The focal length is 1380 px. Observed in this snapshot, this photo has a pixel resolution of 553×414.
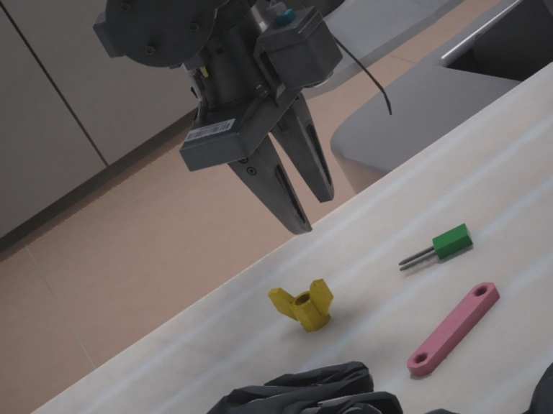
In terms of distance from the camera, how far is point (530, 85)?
1075 mm

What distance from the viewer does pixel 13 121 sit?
109.02 inches

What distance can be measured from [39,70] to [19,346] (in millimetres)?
637

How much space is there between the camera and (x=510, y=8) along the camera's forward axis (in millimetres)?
1786

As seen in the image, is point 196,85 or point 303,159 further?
point 303,159

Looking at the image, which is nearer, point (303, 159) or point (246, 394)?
point (246, 394)

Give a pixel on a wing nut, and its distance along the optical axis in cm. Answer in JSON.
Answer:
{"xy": [319, 295], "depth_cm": 88.6}

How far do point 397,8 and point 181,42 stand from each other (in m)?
0.531

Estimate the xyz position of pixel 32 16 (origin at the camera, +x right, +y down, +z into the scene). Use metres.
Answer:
(-0.484, -0.379, 2.735)

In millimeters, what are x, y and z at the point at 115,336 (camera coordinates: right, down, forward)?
(-258, 208, 2208)

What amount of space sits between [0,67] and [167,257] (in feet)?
2.040

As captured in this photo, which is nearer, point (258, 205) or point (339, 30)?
point (339, 30)

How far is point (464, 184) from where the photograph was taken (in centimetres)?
98.0

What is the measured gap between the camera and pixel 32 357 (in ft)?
7.600

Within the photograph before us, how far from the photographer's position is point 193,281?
88.03 inches

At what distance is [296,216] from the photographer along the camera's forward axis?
0.850 m

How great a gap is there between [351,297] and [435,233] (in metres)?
0.074

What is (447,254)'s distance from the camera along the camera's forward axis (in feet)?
2.928

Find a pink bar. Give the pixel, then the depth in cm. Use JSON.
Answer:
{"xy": [484, 297], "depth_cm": 80.9}

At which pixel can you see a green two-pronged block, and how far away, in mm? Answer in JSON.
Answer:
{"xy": [460, 241], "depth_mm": 888}
